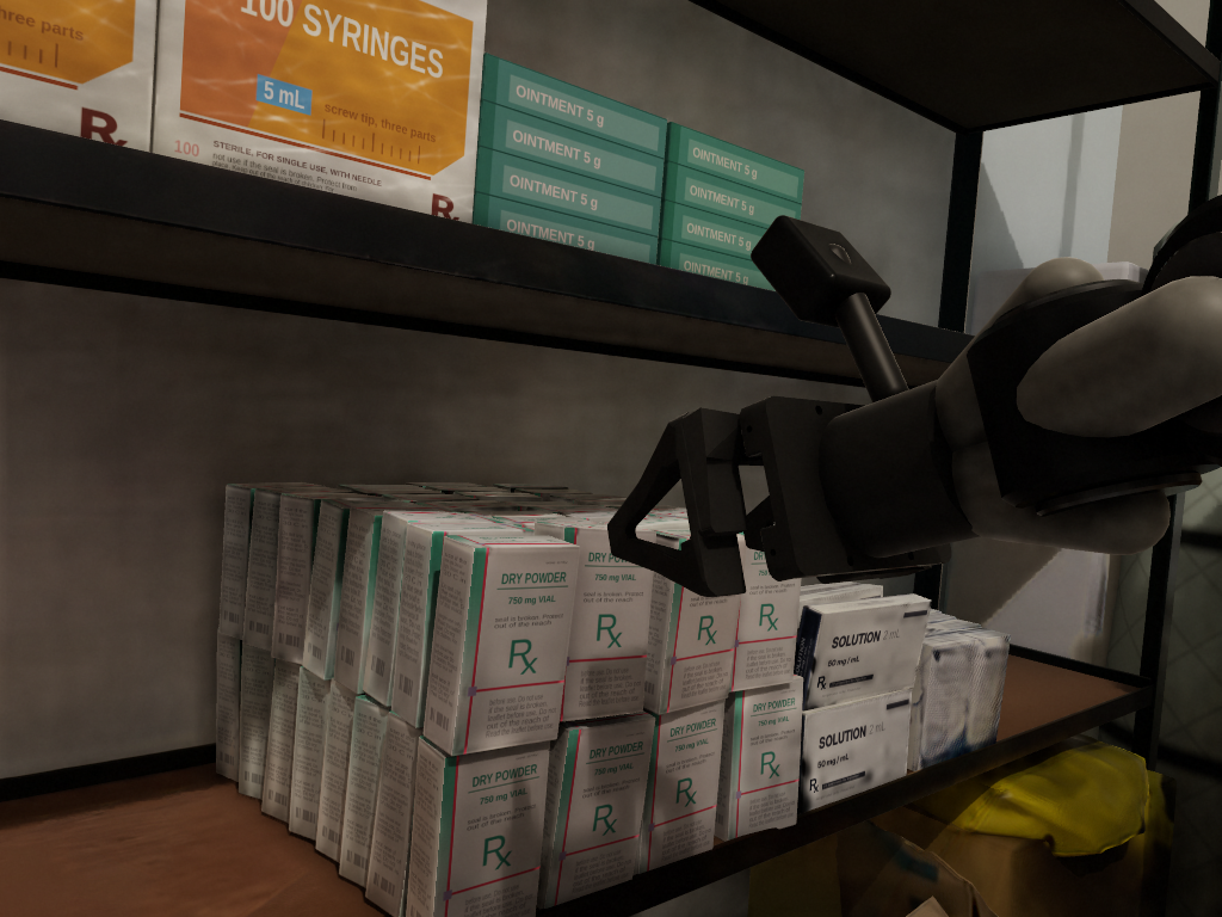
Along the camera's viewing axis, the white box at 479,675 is 47.6 centimeters out.
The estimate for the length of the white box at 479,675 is 11.3 centimeters.
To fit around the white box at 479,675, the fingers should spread 7.4 centimeters.
